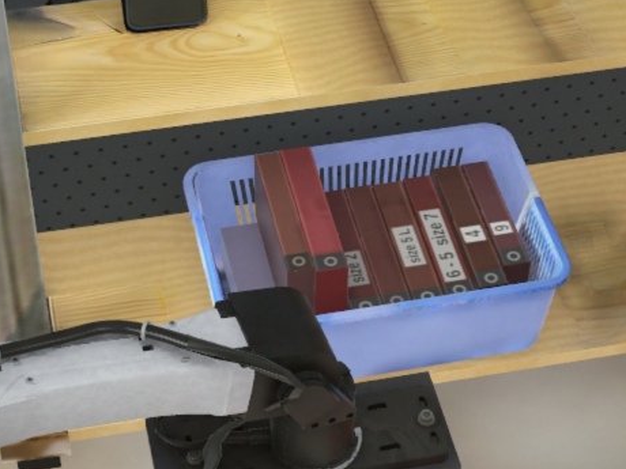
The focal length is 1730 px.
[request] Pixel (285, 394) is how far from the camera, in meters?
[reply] 1.18
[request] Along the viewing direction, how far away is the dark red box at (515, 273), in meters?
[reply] 1.70
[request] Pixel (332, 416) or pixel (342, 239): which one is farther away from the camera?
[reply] pixel (342, 239)
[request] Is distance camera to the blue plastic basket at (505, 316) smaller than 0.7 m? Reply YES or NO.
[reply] NO
